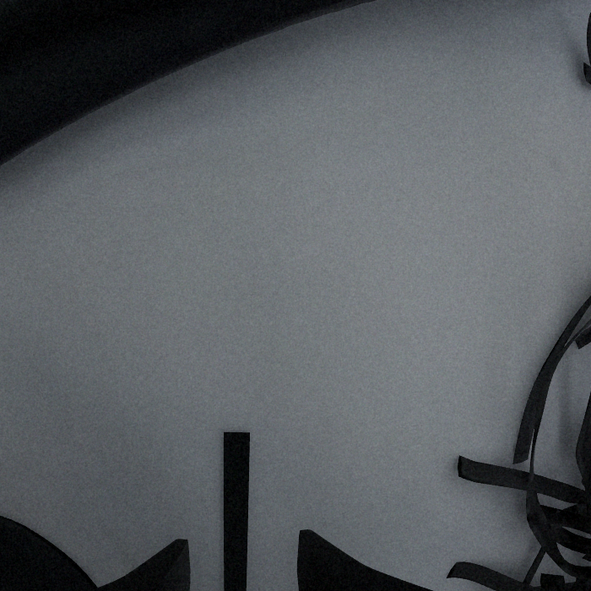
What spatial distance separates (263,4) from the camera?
0.299ft

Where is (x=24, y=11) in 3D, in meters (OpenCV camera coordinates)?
(-0.070, -0.074, 0.079)

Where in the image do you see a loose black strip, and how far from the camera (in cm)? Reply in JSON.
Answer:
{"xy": [480, 474], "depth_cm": 13.6}

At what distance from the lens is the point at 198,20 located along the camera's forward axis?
0.303 feet

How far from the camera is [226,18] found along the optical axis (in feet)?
0.30

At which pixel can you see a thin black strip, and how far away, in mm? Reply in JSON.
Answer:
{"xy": [235, 444], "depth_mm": 127}

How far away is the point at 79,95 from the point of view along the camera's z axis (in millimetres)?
96

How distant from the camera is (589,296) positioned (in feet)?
0.45

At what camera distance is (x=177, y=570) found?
7.7cm

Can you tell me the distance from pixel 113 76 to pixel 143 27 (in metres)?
0.02

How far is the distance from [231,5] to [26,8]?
2.21 inches

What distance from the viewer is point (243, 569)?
0.13 m

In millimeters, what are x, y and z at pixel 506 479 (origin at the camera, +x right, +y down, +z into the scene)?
(77, 67, 134)

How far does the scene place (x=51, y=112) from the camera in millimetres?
95
